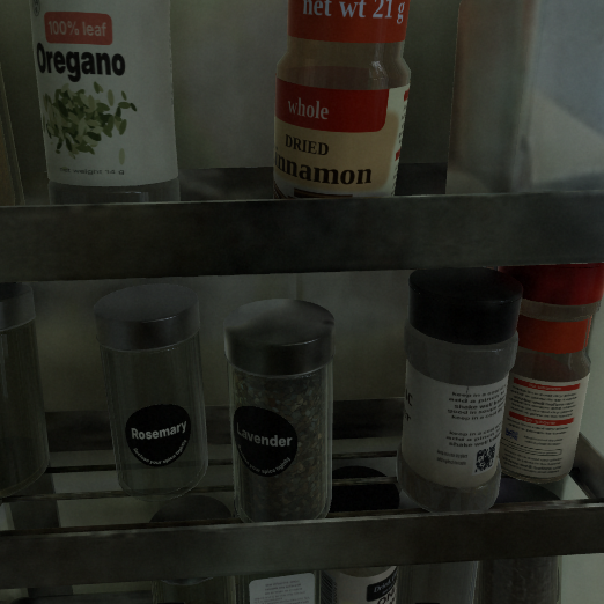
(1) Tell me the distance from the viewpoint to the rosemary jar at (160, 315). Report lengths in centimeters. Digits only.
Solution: 20.4
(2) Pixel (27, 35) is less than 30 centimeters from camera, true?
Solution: Yes
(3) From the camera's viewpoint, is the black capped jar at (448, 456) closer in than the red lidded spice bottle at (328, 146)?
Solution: No
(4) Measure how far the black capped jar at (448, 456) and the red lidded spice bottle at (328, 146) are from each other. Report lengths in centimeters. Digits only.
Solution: 14.0
